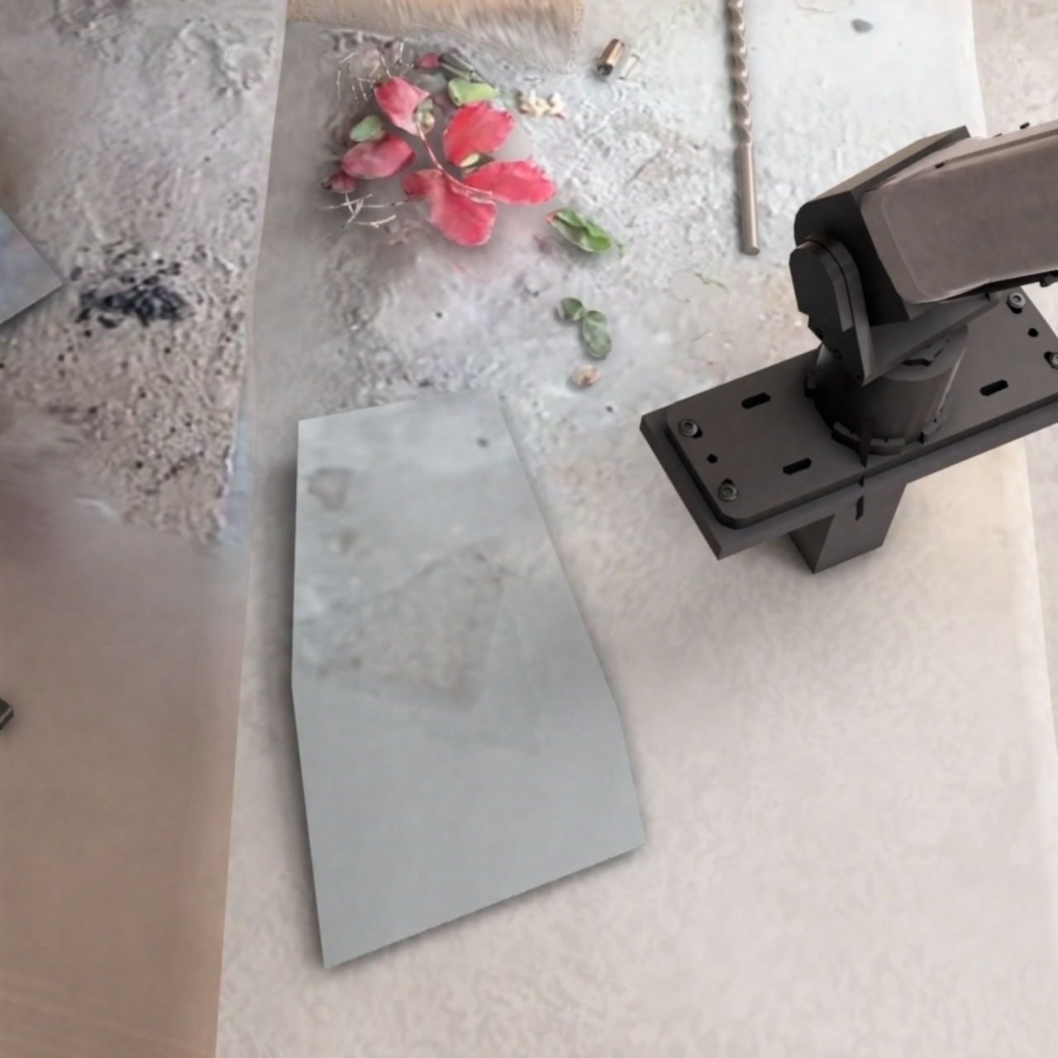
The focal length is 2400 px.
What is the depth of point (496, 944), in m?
1.129
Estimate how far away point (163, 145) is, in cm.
120.2
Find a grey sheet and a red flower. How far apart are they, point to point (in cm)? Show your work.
Grey sheet: at (407, 796), depth: about 115.0 cm
Red flower: at (373, 156), depth: about 132.5 cm
Offset across the image: about 33.6 cm
Depth offset = 132.5 - 115.0 = 17.5 cm
Total distance = sqrt(offset across the image^2 + depth offset^2) = sqrt(33.6^2 + 17.5^2) = 37.9 cm
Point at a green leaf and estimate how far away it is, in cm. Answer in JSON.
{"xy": [598, 335], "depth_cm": 130.4}
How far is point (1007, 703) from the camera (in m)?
1.213
